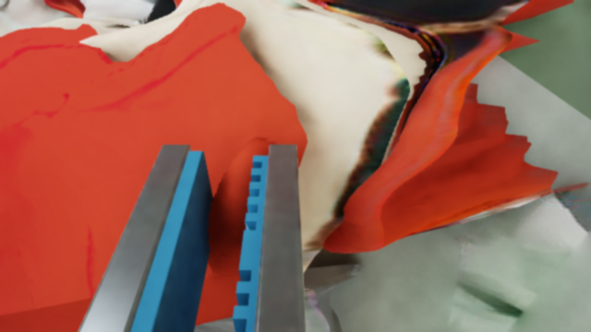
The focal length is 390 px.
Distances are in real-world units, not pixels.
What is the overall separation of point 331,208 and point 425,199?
0.146 ft

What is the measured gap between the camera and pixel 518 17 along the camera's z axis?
16.4 cm

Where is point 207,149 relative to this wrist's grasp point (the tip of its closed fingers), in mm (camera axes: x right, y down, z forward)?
(-11, -9, 20)

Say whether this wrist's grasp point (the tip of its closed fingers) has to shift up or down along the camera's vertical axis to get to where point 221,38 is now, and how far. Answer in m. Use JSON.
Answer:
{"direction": "up", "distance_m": 0.041}

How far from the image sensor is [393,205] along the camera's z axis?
127mm

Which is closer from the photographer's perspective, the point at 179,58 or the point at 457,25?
the point at 179,58

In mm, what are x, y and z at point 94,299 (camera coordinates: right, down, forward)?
(-29, 19, 56)

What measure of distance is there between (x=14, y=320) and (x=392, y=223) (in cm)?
13.6

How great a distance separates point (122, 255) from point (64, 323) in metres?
0.098

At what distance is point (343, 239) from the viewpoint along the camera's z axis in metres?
0.122

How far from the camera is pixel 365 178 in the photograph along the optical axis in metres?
0.127

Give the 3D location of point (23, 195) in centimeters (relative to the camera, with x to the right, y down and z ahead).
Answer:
(-9.0, 1.0, 13.0)

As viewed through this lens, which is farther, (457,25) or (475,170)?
(475,170)

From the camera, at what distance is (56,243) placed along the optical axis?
0.127 m

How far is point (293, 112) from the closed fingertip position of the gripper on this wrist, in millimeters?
27

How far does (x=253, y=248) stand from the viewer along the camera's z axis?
0.064 metres

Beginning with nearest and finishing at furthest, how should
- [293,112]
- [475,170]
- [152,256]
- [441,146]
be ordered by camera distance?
[152,256]
[293,112]
[441,146]
[475,170]

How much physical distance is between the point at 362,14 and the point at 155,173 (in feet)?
0.300

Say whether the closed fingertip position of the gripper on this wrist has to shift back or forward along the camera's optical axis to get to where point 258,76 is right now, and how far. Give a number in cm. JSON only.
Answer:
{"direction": "forward", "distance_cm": 1.8}

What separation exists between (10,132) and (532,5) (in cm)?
19.4

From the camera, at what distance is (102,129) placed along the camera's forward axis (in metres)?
0.124

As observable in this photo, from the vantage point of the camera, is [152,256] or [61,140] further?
[61,140]

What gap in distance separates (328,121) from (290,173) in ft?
0.167

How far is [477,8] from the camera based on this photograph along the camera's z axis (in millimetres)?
138

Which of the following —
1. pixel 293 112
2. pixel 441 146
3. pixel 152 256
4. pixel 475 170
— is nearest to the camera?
pixel 152 256

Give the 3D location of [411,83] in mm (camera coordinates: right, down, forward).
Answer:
(38, -27, 129)

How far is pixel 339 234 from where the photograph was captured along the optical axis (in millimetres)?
123
